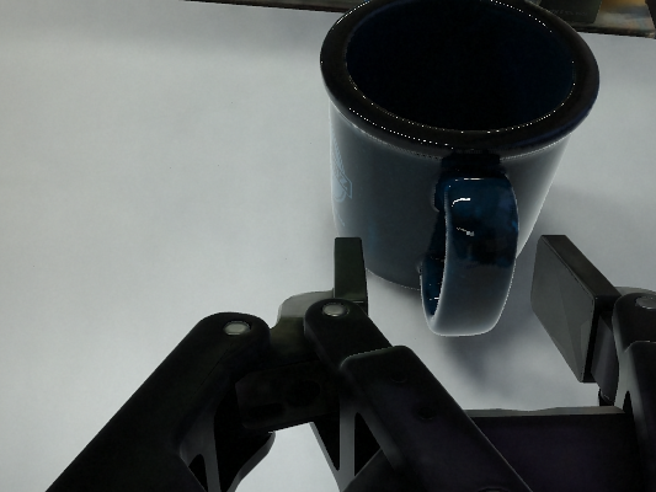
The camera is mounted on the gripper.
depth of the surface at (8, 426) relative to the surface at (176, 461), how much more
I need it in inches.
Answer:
approx. 6.4in
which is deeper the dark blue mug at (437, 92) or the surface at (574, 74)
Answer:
the dark blue mug at (437, 92)
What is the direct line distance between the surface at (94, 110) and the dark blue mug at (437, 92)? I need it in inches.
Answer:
approx. 7.7in
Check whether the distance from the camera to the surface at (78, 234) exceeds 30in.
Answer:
no
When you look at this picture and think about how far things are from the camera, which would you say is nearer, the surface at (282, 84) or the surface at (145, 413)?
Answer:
the surface at (145, 413)
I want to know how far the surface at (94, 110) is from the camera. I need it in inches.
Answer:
approx. 14.3in
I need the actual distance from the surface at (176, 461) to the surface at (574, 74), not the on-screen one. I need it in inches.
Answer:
approx. 8.1in
